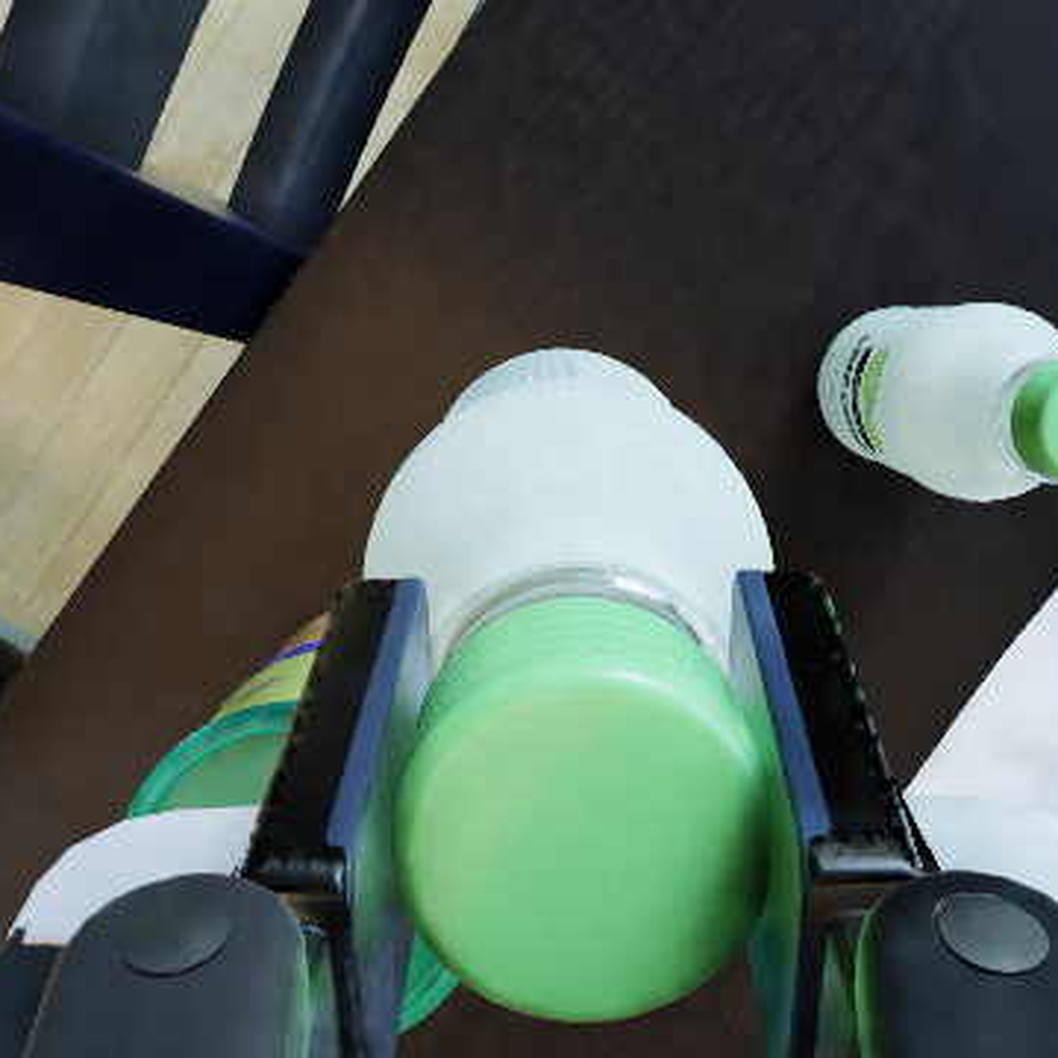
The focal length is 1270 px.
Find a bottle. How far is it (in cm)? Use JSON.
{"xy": [894, 392], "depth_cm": 31.1}
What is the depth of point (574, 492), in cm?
13.0
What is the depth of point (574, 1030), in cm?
44.5
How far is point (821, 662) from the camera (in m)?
0.09
